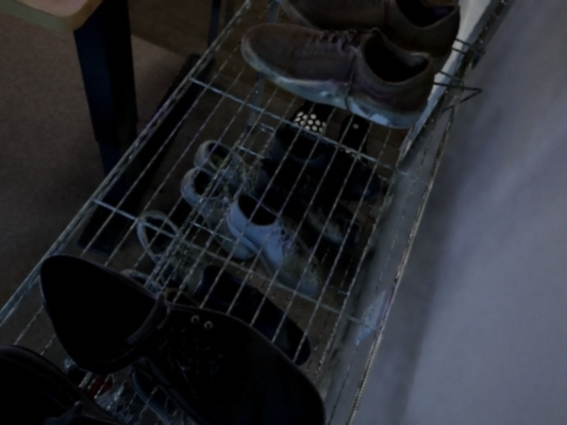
Input: Compute the depth of the black shoe seen at (135, 323) in camera coordinates.
a) 33.2 centimeters b) 52.0 centimeters
Output: b)
Input: Which has the lower depth value, the wire shoe rack seen at (379, 203) or the brown shoe seen at (356, 61)?
a) the wire shoe rack b) the brown shoe
Output: b)
Input: Depth to point (24, 124), please.
a) 67.3 centimeters b) 133.4 centimeters
Output: b)
Input: What is the Euclidean distance between the wire shoe rack seen at (379, 203) and the brown shoe seen at (356, 61)?
a) 131.7 centimeters b) 259.6 centimeters c) 66.8 centimeters d) 33.9 centimeters
Output: c)
Input: Distance of point (24, 97) from the lens?
a) 840.3 centimeters b) 459.8 centimeters c) 251.6 centimeters d) 137.7 centimeters
Output: d)
Input: depth from camera for point (138, 79)
a) 550.5 centimeters b) 147.7 centimeters c) 285.1 centimeters d) 76.5 centimeters
Output: b)
Input: whether point (443, 168) is farther from the viewer than point (554, 201)
a) No b) Yes
Output: b)
